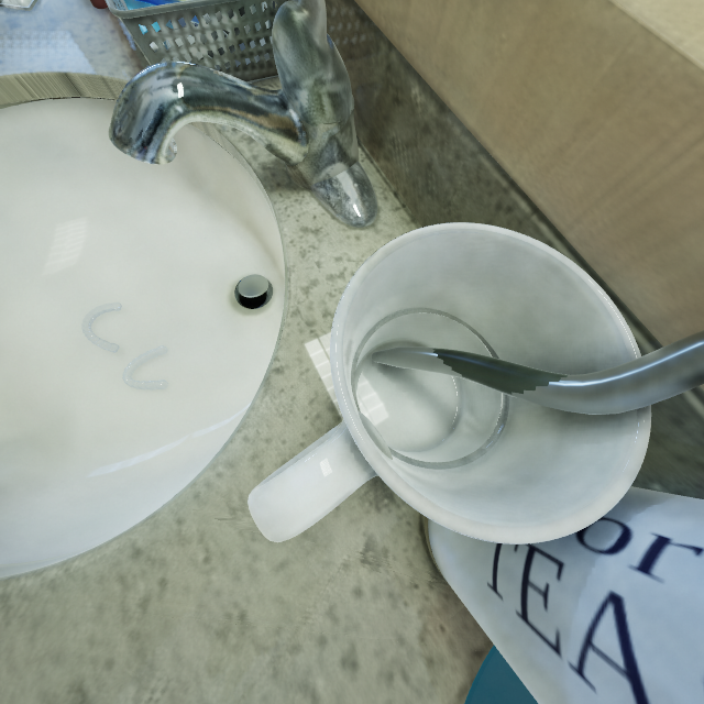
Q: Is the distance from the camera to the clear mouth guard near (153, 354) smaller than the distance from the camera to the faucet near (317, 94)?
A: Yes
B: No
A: B
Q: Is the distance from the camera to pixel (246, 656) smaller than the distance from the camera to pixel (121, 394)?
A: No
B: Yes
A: B
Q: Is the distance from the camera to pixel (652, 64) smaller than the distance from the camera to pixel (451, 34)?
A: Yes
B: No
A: A
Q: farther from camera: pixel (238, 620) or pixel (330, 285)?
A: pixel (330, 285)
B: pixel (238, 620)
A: A
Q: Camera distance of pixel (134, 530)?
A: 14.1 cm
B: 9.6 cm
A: A
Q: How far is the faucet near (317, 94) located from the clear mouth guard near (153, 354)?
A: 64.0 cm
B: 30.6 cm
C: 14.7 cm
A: B
